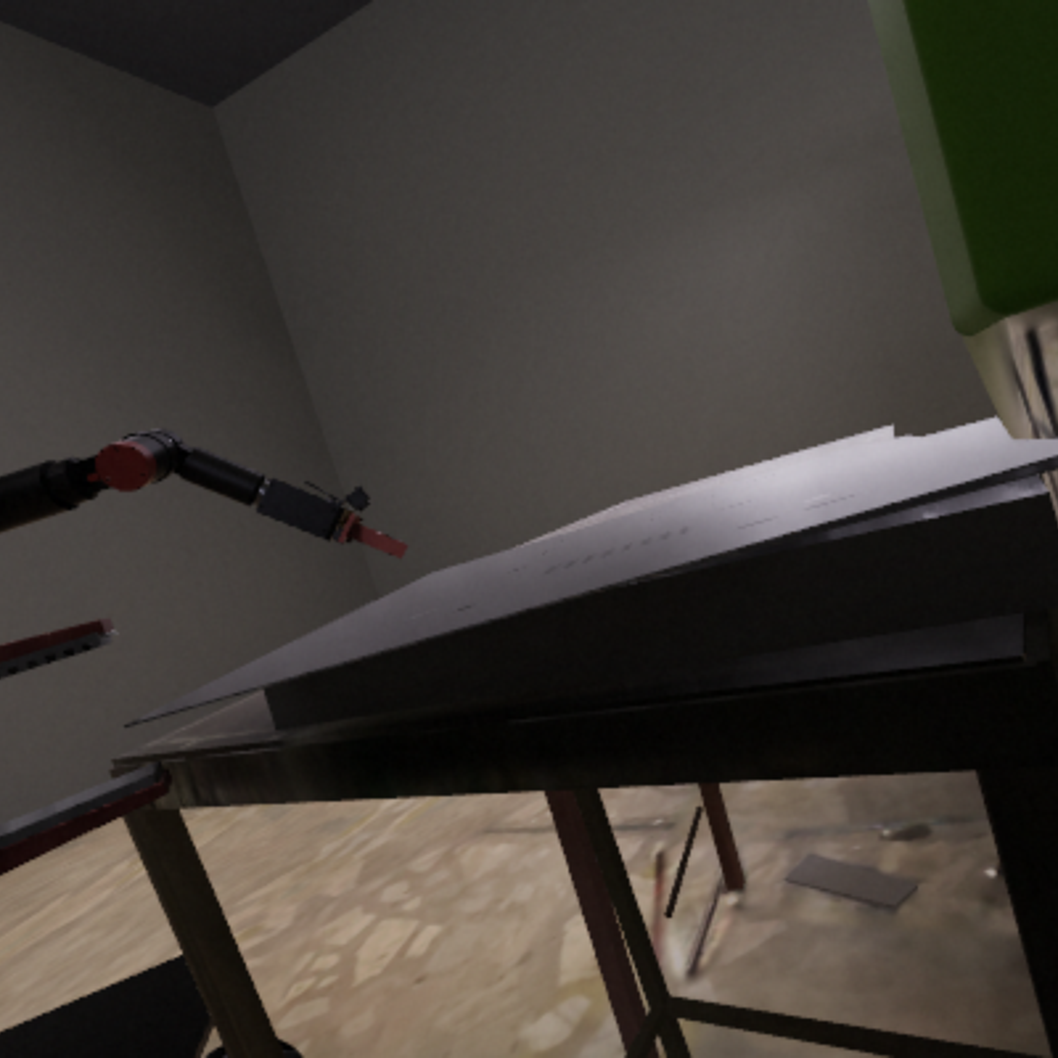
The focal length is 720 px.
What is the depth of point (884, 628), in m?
0.185
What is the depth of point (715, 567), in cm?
20.1
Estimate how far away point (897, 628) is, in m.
0.184
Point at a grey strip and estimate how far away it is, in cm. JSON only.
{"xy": [897, 892], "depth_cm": 98.8}
